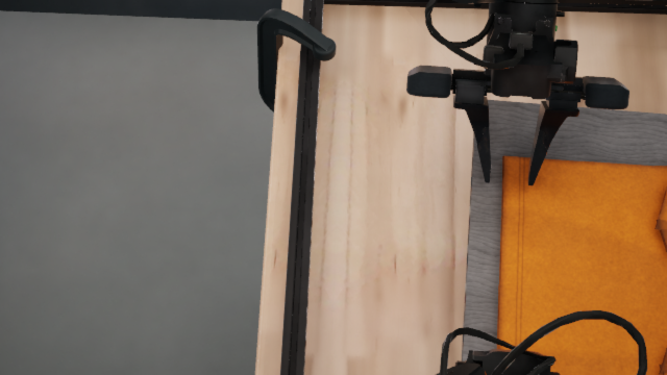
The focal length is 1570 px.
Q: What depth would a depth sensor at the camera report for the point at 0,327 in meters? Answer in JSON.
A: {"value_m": 2.32}
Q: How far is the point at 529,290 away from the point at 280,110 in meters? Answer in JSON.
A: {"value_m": 0.34}
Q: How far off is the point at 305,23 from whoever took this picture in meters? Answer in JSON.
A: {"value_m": 1.51}
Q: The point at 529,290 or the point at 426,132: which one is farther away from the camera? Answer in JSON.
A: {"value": "point at 426,132"}
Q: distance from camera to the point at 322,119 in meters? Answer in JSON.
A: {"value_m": 1.50}
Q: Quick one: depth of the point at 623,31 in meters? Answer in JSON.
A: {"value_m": 1.57}
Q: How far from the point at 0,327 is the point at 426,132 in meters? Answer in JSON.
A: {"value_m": 1.04}
